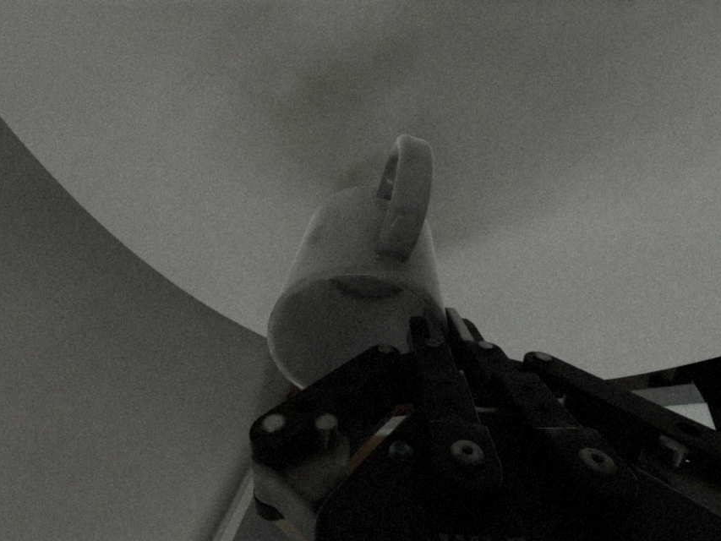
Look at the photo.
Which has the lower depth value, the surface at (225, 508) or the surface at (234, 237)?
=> the surface at (234, 237)
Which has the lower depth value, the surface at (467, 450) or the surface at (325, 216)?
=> the surface at (467, 450)
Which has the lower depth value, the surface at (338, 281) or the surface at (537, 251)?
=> the surface at (338, 281)
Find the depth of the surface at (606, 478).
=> 63 mm
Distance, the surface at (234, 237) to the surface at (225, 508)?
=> 605 mm
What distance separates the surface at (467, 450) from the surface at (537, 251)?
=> 275 mm
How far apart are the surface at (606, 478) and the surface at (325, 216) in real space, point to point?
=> 148 mm
